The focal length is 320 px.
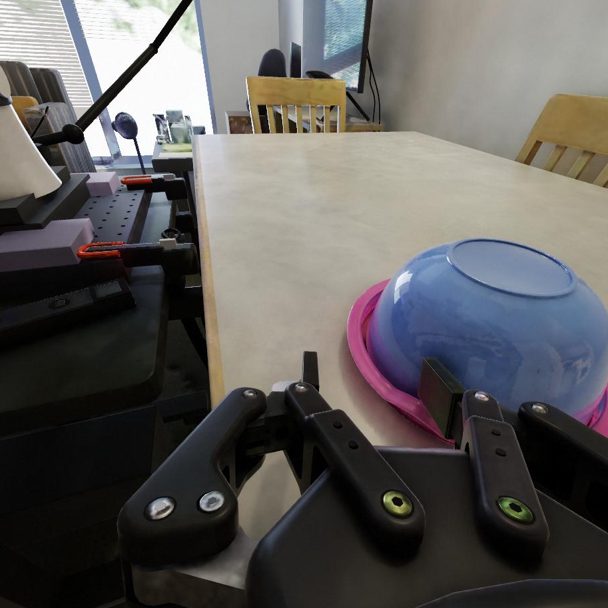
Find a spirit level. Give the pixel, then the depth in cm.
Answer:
(37, 323), 26.8 cm

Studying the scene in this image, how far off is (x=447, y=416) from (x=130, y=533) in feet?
0.38

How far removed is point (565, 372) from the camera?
14.7 centimetres

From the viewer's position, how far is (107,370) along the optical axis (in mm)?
247

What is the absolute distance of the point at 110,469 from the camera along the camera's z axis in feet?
2.22

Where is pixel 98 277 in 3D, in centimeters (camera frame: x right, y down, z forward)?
(-21.1, -2.7, 33.5)

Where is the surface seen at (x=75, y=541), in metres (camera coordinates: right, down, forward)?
(-0.542, 0.566, 0.774)

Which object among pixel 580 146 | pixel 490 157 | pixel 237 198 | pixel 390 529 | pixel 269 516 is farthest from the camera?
pixel 490 157

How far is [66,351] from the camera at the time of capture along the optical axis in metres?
0.26

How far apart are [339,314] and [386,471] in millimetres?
196

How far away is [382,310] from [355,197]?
35.4 centimetres

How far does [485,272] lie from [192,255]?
0.924 ft

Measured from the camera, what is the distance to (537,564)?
0.06 metres

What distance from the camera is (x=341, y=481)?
7.4cm

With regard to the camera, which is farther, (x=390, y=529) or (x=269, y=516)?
(x=269, y=516)

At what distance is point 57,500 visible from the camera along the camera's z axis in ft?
2.08

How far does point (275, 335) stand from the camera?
0.24m

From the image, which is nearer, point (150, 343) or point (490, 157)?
point (150, 343)
